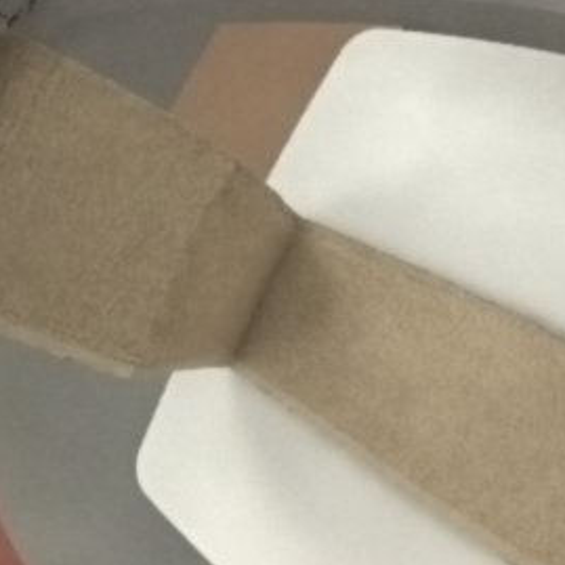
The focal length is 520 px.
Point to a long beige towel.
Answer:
(95, 238)

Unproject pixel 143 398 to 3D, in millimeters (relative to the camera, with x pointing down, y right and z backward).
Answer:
(401, -501, -1792)

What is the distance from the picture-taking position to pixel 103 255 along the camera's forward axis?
30.7 cm

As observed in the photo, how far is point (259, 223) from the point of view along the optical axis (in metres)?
0.42

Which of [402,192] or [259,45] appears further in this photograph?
[259,45]

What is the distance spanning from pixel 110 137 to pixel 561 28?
1.45 m

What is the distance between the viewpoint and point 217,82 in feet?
6.20

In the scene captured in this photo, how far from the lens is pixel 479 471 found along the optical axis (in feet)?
1.13

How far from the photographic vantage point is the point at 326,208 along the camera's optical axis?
1.687ft

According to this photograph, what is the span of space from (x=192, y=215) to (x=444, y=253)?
21.7cm

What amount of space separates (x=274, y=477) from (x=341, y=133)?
0.35 m

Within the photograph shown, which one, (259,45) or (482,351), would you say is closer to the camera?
(482,351)

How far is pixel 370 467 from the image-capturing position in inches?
15.61

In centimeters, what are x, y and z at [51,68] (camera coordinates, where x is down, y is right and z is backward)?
(-11.8, -13.2, -25.7)

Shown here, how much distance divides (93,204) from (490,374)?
29.7cm

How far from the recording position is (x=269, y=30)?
180.9 centimetres

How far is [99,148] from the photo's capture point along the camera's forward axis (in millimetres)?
289

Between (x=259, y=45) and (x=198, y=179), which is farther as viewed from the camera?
(x=259, y=45)
